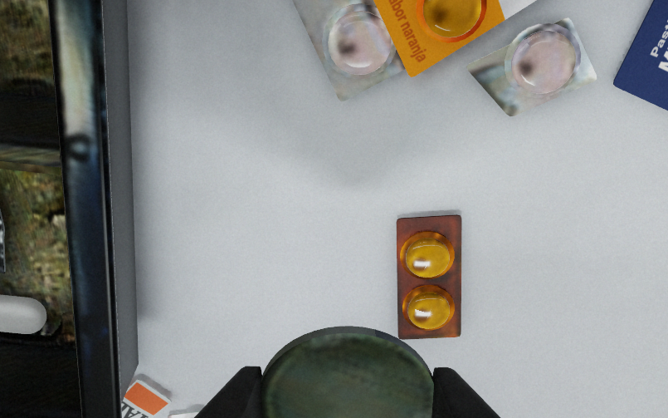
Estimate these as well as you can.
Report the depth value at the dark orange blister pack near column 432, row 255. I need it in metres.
0.153 metres
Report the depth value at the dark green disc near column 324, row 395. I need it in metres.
0.112 metres
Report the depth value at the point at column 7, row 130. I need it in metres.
0.126 metres
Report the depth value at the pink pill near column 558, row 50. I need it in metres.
0.132 metres
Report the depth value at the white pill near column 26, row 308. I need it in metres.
0.160 metres
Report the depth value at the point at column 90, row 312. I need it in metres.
0.127 metres
